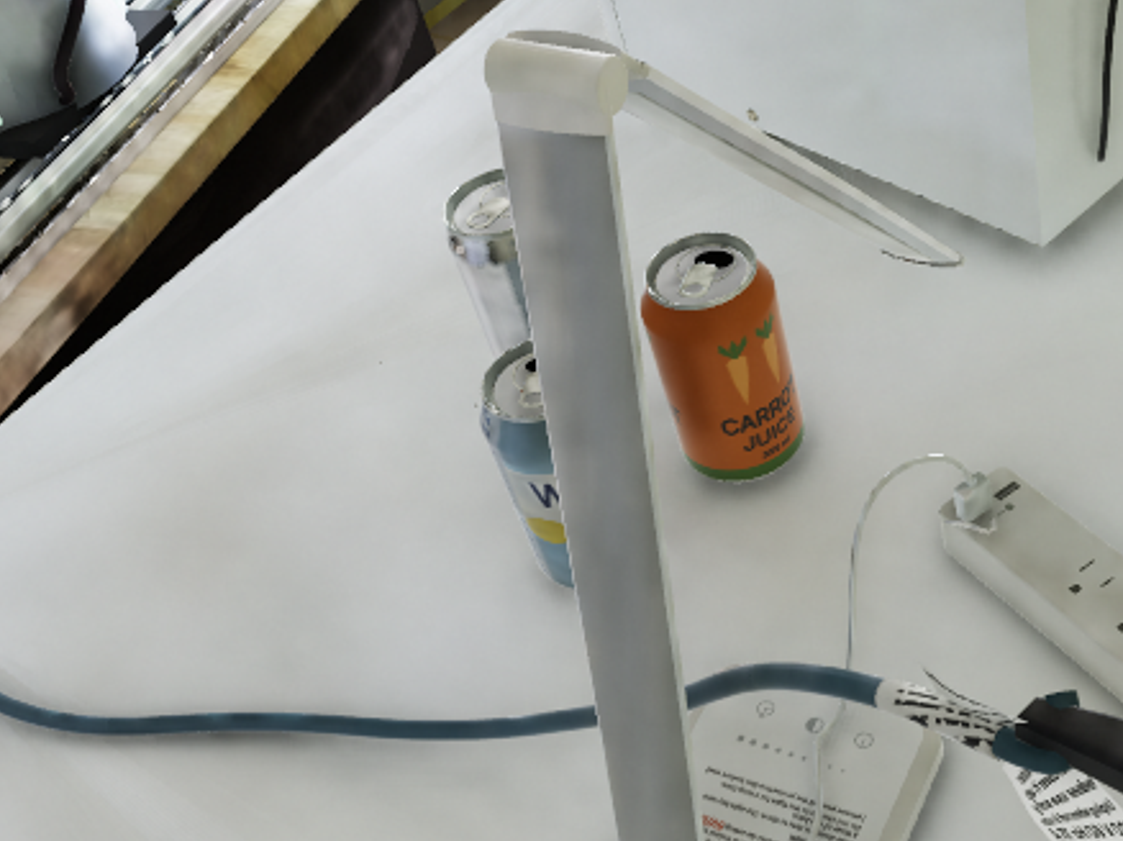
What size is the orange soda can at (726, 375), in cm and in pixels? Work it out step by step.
True size ≈ 12.6 cm
Endpoints: (692, 236), (752, 479)
Size in pixels = sqrt((752 - 692)^2 + (479 - 236)^2) = 250 px
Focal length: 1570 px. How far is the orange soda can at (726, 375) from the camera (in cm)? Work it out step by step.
Distance from the camera = focal length * true size / size in pixels = 1570 * 12.6 / 250 = 79.1 cm
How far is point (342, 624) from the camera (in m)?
0.793
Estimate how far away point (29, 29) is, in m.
1.091
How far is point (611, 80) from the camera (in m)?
0.392
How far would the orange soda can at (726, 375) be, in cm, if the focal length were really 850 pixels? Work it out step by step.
Distance from the camera = focal length * true size / size in pixels = 850 * 12.6 / 250 = 42.8 cm
